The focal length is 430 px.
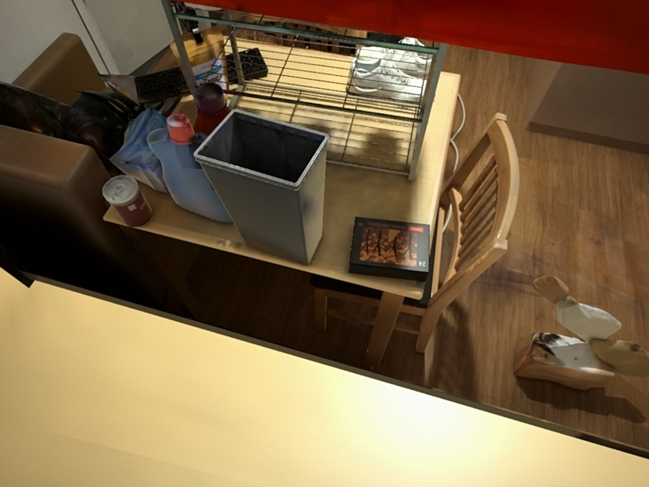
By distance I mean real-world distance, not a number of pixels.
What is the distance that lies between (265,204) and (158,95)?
0.802 m

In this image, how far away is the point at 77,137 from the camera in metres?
1.387

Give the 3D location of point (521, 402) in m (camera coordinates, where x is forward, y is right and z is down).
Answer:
(1.649, 0.762, 0.615)

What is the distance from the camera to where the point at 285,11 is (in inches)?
20.31

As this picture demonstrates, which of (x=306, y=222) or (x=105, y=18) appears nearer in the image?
(x=306, y=222)

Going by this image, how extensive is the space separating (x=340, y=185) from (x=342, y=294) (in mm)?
389

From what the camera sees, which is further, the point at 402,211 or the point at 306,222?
the point at 402,211

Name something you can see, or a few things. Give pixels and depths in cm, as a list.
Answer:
- metal shoe rack (440, 51): 88.9 cm
- can (132, 209): 111.4 cm
- gray container (253, 186): 84.9 cm
- wooden chair (490, 217): 117.1 cm
- black box (371, 256): 106.1 cm
- black keyboard (150, 88): 145.1 cm

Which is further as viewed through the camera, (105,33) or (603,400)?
(105,33)

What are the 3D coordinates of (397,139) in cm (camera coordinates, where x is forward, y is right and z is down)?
(133.6, 22.7, -32.6)

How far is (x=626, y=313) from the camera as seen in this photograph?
1.838 m

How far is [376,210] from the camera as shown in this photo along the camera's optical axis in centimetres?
119.4

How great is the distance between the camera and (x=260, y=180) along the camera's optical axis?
81.1cm

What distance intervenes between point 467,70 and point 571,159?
858 mm

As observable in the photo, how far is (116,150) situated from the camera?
137.3cm

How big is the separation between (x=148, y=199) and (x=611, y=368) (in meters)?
1.646

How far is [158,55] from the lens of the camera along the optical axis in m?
2.749

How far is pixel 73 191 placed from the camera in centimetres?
119.1
